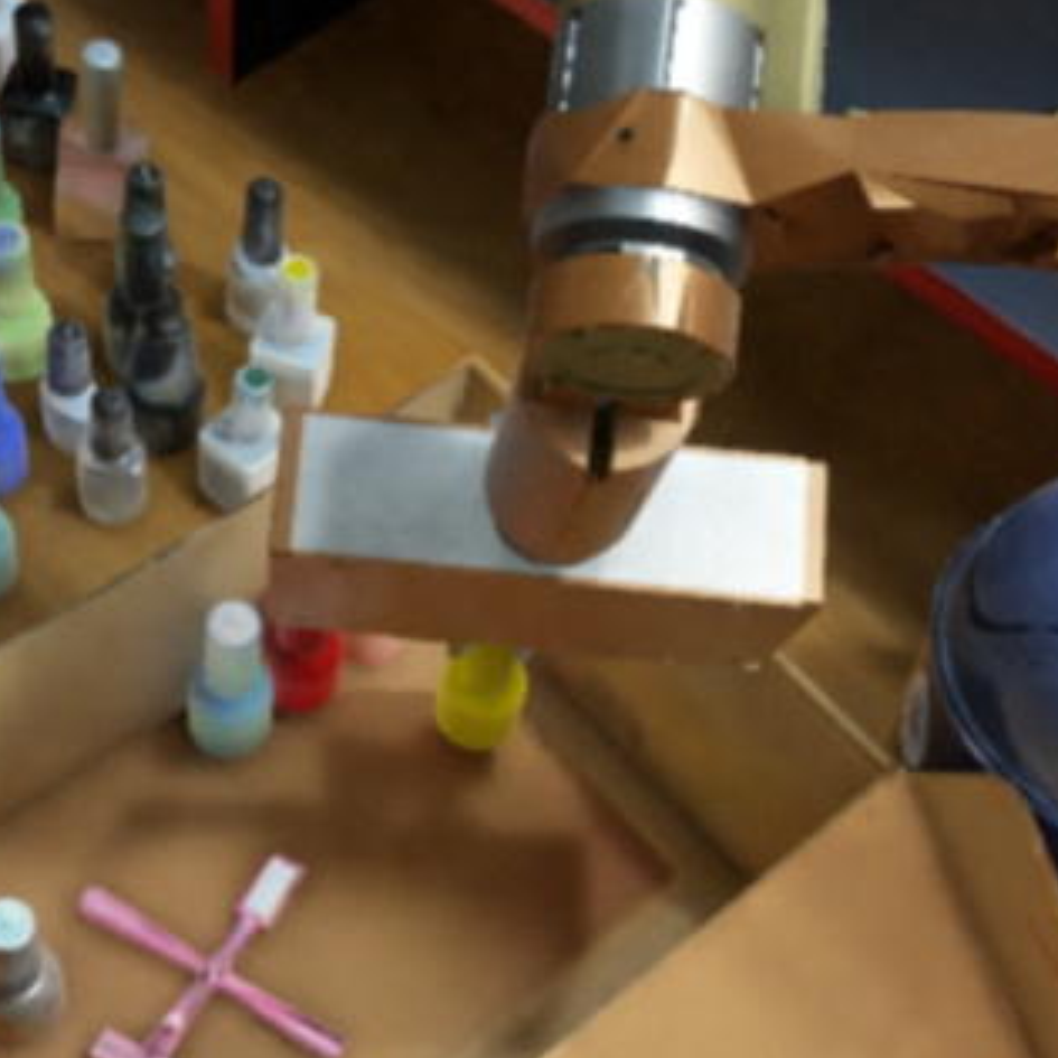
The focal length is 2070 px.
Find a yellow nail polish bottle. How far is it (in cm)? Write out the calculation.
Position in the image: (471, 723)
Opposite edges: (437, 700), (520, 705)
Apparent size = sqrt((520 - 437)^2 + (705 - 700)^2) = 83 px
Physical size ≈ 3.1 cm
Distance from the camera = focal length * physical size / apparent size = 2070 * 3.1 / 83 = 77.3 cm
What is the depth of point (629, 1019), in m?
0.62
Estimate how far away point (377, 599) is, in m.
0.61
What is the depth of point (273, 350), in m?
0.85
